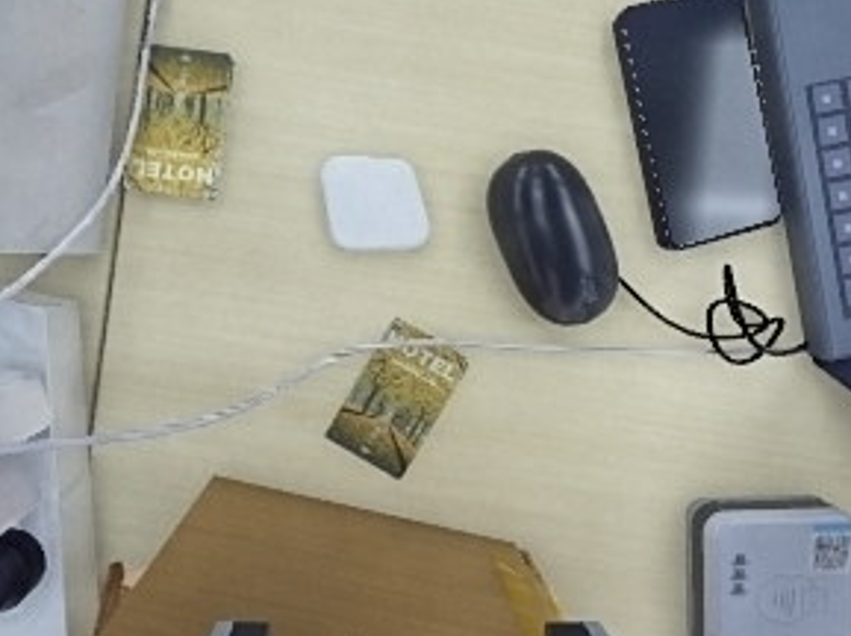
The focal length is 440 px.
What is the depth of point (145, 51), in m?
0.254
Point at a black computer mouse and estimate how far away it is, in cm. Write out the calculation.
Position in the image: (555, 245)
Edge pixels: (518, 153), (586, 323)
Apparent size = √((586 − 518)² + (323 − 153)²) = 183 px
Actual size ≈ 10.2 cm
Depth = focal length × actual size / apparent size = 440 × 10.2 / 183 = 24.5 cm
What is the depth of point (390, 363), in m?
0.267
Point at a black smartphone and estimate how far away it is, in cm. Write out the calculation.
Position in the image: (708, 72)
Edge pixels: (633, 131), (762, 105)
Apparent size = √((762 − 633)² + (131 − 105)²) = 132 px
Actual size ≈ 7.3 cm
Depth = focal length × actual size / apparent size = 440 × 7.3 / 132 = 24.3 cm
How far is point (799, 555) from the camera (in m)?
0.246
